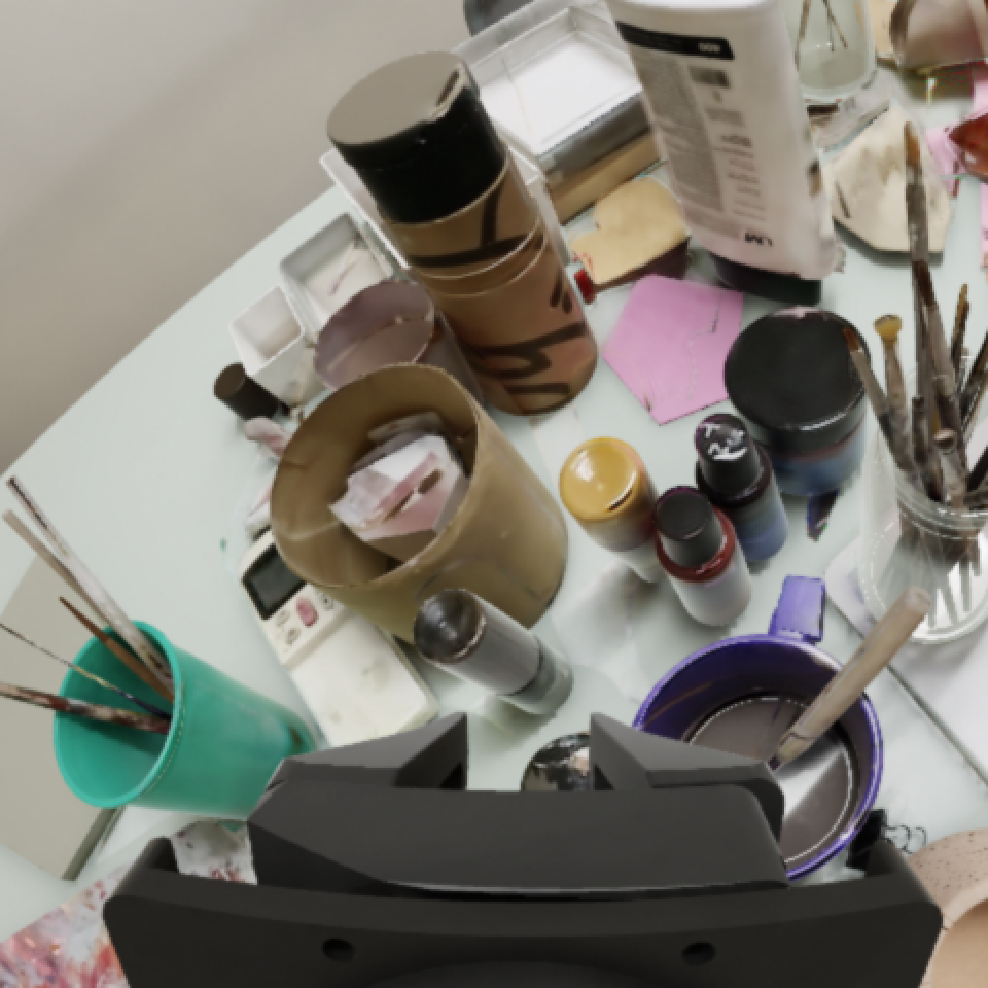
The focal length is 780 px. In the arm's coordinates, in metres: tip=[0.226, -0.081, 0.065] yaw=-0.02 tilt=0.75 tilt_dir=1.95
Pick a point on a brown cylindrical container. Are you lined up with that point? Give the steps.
Brown cylindrical container: pixel (525, 569)
Spot straight below the gripper: (634, 779)
Offset right in the picture ≈ -0.054 m
Offset up in the picture ≈ 0.102 m
Picture right, in the arm's axes = (cos(yaw), sin(yaw)) = (cos(-0.02), sin(-0.02)) = (1.000, -0.020)
Picture up, in the arm's axes = (-sin(yaw), cos(yaw)) = (0.020, 1.000)
Move = offset right × picture right + offset up × picture up = -0.054 × (1.000, -0.020) + 0.102 × (0.020, 1.000) = (-0.052, 0.103) m
New position = tip + move = (0.226, -0.081) + (-0.052, 0.103) = (0.174, 0.022) m
Distance to move = √((-0.052)² + 0.103²) = 0.115 m
Lined up (within 0.02 m)? 0.115 ≥ 0.02, so no
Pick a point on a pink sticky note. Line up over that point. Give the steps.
Pink sticky note: pixel (678, 355)
Spot straight below the gripper: (634, 779)
Offset right in the picture ≈ 0.021 m
Offset up in the picture ≈ 0.232 m
Picture right, in the arm's axes = (cos(yaw), sin(yaw)) = (cos(-0.02), sin(-0.02)) = (1.000, -0.020)
Picture up, in the arm's axes = (-sin(yaw), cos(yaw)) = (0.020, 1.000)
Move = offset right × picture right + offset up × picture up = 0.021 × (1.000, -0.020) + 0.232 × (0.020, 1.000) = (0.026, 0.232) m
New position = tip + move = (0.226, -0.081) + (0.026, 0.232) = (0.252, 0.151) m
Distance to move = √(0.026² + 0.232²) = 0.233 m
Lined up before moving (within 0.02 m)? 0.233 ≥ 0.02, so no
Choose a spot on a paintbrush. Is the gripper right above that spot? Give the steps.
Paintbrush: pixel (910, 151)
Spot straight below the gripper: (634, 779)
Offset right in the picture ≈ 0.121 m
Offset up in the picture ≈ 0.136 m
Picture right, in the arm's axes = (cos(yaw), sin(yaw)) = (cos(-0.02), sin(-0.02)) = (1.000, -0.020)
Picture up, in the arm's axes = (-sin(yaw), cos(yaw)) = (0.020, 1.000)
Move = offset right × picture right + offset up × picture up = 0.121 × (1.000, -0.020) + 0.136 × (0.020, 1.000) = (0.124, 0.134) m
New position = tip + move = (0.226, -0.081) + (0.124, 0.134) = (0.350, 0.053) m
Distance to move = √(0.124² + 0.134²) = 0.183 m
Lined up (within 0.02 m)? 0.183 ≥ 0.02, so no
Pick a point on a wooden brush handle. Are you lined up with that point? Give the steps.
Wooden brush handle: pixel (881, 649)
Spot straight below the gripper: (634, 779)
Offset right in the picture ≈ 0.090 m
Offset up in the picture ≈ 0.025 m
Picture right, in the arm's axes = (cos(yaw), sin(yaw)) = (cos(-0.02), sin(-0.02)) = (1.000, -0.020)
Picture up, in the arm's axes = (-sin(yaw), cos(yaw)) = (0.020, 1.000)
Move = offset right × picture right + offset up × picture up = 0.090 × (1.000, -0.020) + 0.025 × (0.020, 1.000) = (0.090, 0.023) m
New position = tip + move = (0.226, -0.081) + (0.090, 0.023) = (0.316, -0.058) m
Distance to move = √(0.090² + 0.023²) = 0.093 m
Lined up (within 0.02 m)? 0.093 ≥ 0.02, so no
